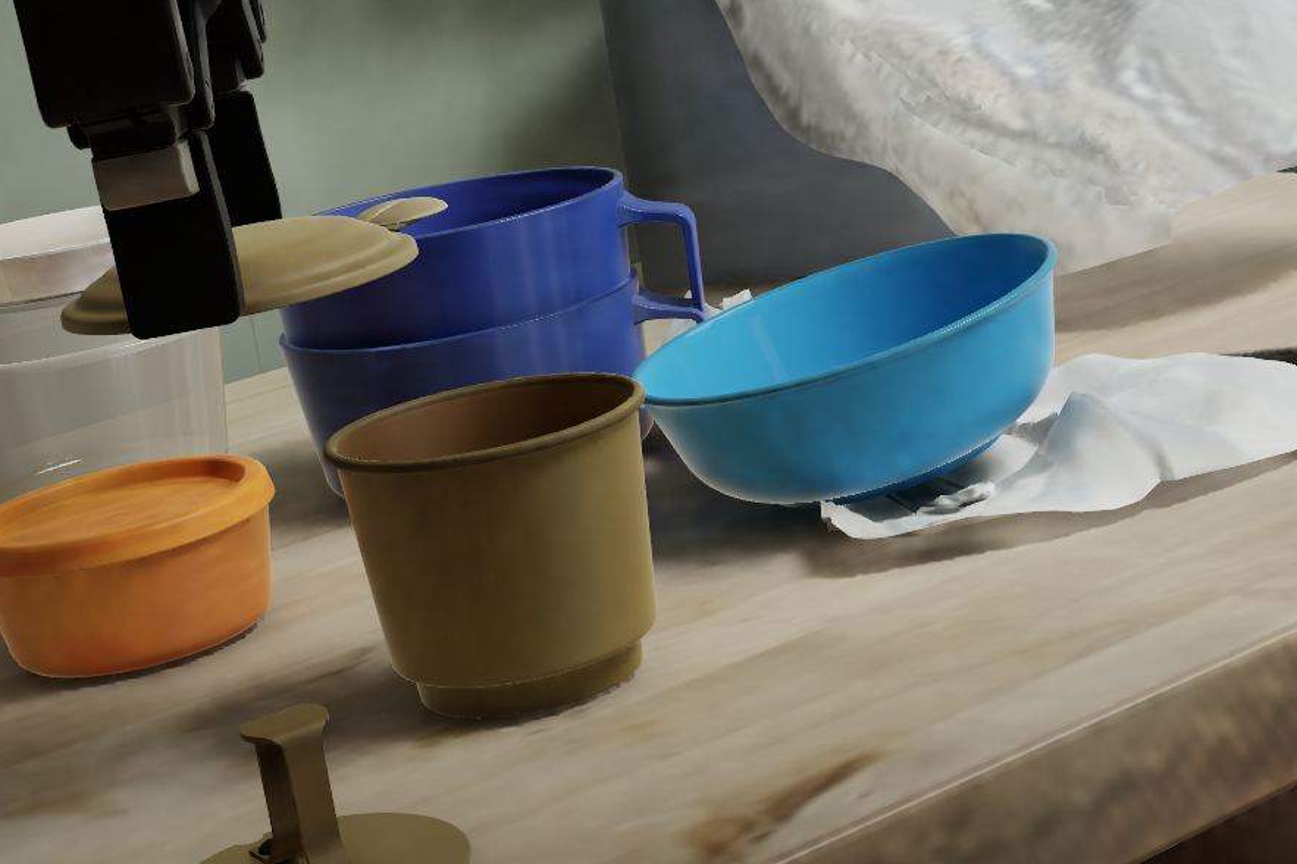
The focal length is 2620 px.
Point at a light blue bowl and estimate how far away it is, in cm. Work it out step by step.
Pixel: (927, 388)
Opposite edges: (671, 444), (1054, 316)
Size in pixels = sqrt((1054 - 671)**2 + (444 - 316)**2) = 404 px
Physical size ~ 10.0 cm
Depth = focal length * physical size / size in pixels = 2620 * 10.0 / 404 = 64.9 cm
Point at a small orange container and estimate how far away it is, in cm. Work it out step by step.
Pixel: (131, 629)
Opposite edges: (1, 634), (271, 570)
Size in pixels = sqrt((271 - 1)**2 + (634 - 570)**2) = 277 px
Physical size ~ 6.8 cm
Depth = focal length * physical size / size in pixels = 2620 * 6.8 / 277 = 64.3 cm
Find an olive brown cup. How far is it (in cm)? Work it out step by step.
Pixel: (491, 506)
Opposite edges: (367, 576), (648, 519)
Size in pixels = sqrt((648 - 367)**2 + (576 - 519)**2) = 287 px
Physical size ~ 6.1 cm
Depth = focal length * physical size / size in pixels = 2620 * 6.1 / 287 = 55.7 cm
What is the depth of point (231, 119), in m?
0.575
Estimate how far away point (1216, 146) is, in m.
0.807
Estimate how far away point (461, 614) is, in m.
0.546
